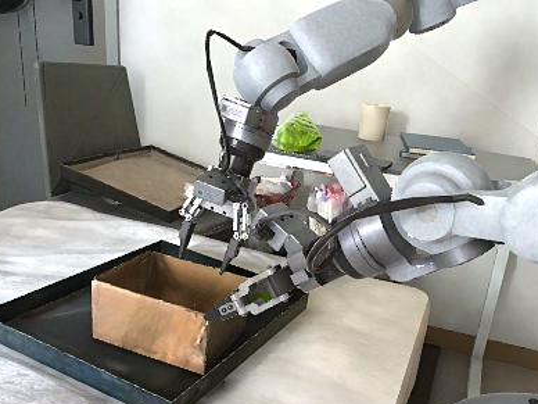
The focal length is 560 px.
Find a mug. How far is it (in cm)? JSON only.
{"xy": [375, 129], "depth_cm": 143.8}
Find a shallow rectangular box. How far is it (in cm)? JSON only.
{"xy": [131, 175], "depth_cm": 157.1}
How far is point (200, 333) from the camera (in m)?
0.769
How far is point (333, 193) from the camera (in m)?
1.525
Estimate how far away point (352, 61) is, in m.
0.860
